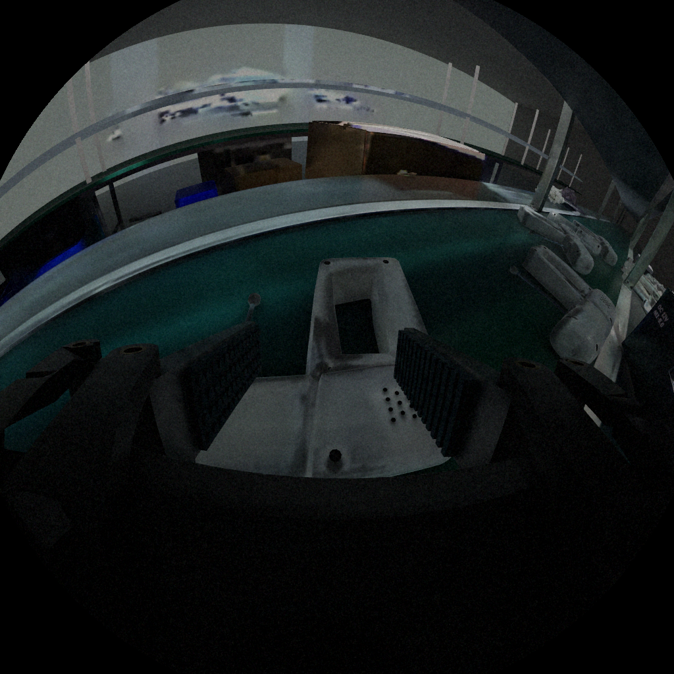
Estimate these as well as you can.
<question>distance from camera to pixel (254, 395)? (in centimetres) No need to be exact. Write numbers in words.</question>
<answer>Fourteen centimetres</answer>
<question>Distance from camera to pixel (333, 414): does it exceed 30 centimetres?</question>
<answer>No</answer>
<question>What is the Euclidean distance between pixel (333, 414) and pixel (374, 361)? (in centimetres) No need to be exact. Write numbers in words.</question>
<answer>Five centimetres</answer>
<question>how far away is pixel (357, 597) from the camera in this shot
(in centimetres) No need to be exact. Write numbers in words.</question>
<answer>One centimetre</answer>
<question>Figure out the depth difference between pixel (390, 220) and the closer pixel (279, 401)
(in centimetres) No need to be exact. Write numbers in words.</question>
<answer>Twenty-seven centimetres</answer>
<question>Estimate how far from the lens pixel (298, 389) is. (in centimetres) No need to be exact. Write numbers in words.</question>
<answer>Fourteen centimetres</answer>
<question>Depth to pixel (374, 361), please. (in centimetres) No need to be exact. Write numbers in words.</question>
<answer>Seventeen centimetres</answer>
<question>What is the direct line distance between pixel (357, 597) and pixel (390, 220)? (in centimetres) No need to be exact. Write numbers in words.</question>
<answer>Forty-five centimetres</answer>
